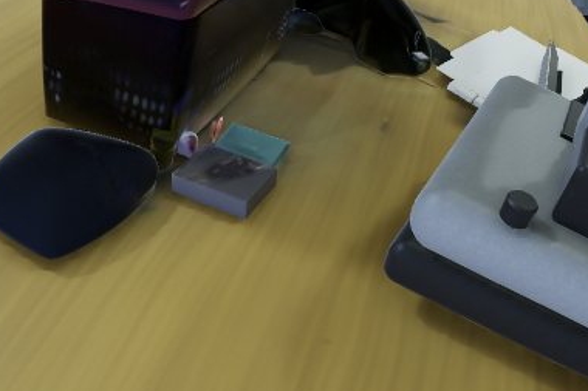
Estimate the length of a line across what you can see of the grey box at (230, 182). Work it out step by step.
True span: about 13.9 cm
Edges: (182, 164), (266, 196)
Span in pixels = sqrt((266 - 182)^2 + (196 - 164)^2) = 90 px
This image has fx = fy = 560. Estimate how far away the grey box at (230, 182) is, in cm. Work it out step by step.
Depth = focal length * true span / span in pixels = 560 * 13.9 / 90 = 86.5 cm
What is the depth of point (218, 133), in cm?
97.2
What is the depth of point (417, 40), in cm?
132.6
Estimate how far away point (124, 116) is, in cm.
85.4
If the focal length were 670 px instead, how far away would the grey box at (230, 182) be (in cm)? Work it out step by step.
Depth = focal length * true span / span in pixels = 670 * 13.9 / 90 = 103.5 cm
